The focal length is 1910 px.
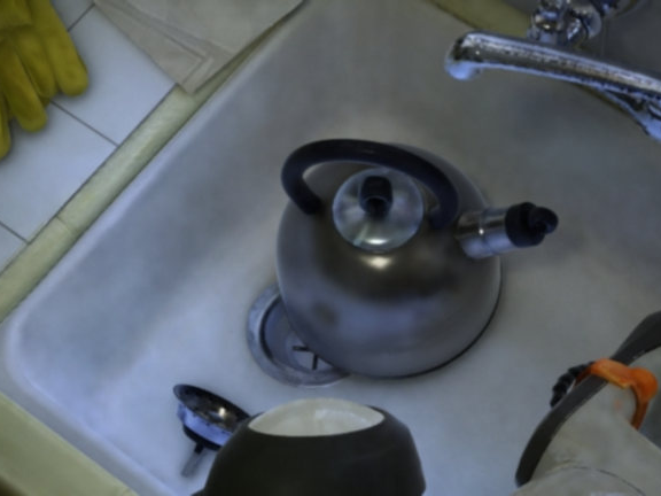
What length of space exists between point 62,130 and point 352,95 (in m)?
0.29

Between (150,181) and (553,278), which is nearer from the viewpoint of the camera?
(150,181)

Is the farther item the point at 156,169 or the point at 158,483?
the point at 156,169

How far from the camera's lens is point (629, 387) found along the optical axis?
1.16 m

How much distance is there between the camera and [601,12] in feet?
4.62

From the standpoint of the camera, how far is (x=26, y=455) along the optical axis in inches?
54.96

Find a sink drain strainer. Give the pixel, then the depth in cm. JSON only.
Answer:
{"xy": [210, 419], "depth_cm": 157.0}

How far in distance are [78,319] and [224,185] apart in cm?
18.1

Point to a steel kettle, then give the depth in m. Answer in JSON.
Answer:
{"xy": [406, 316], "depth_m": 1.533}

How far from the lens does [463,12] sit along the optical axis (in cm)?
158.0

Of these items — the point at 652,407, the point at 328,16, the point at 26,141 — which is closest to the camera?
the point at 652,407

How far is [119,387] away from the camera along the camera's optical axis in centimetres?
162.7

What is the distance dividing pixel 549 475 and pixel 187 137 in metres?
0.63

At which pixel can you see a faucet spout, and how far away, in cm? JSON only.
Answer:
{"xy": [515, 55], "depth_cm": 131.1}

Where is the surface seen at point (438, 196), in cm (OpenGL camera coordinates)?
(8.4, 4.0, -148.1)

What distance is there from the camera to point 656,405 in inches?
47.74

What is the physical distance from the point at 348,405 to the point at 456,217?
1.922ft

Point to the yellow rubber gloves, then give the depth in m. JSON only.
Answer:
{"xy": [0, 63], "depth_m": 1.528}

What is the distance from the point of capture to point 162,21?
62.15 inches

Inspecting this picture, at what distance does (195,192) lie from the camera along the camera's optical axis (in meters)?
1.60

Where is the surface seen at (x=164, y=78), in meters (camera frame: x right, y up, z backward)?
(-0.136, 0.138, -1.555)
